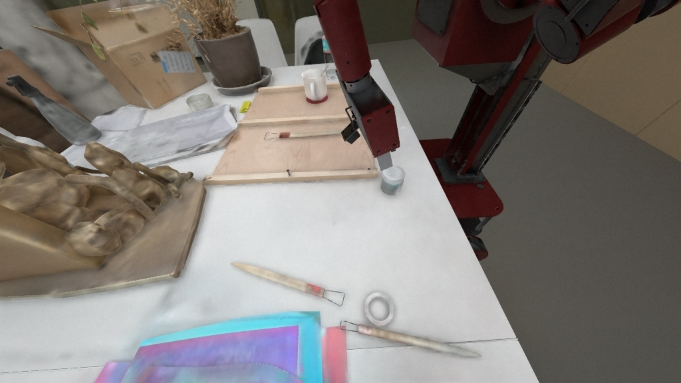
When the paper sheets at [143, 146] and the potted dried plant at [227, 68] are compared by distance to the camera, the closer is the paper sheets.
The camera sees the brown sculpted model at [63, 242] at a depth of 32 cm.
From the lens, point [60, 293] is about 34 cm away.
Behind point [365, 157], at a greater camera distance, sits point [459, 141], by 36 cm.
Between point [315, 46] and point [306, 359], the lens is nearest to point [306, 359].
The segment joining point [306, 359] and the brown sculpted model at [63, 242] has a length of 43 cm.
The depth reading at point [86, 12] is 70 cm.
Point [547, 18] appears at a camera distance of 25 cm.
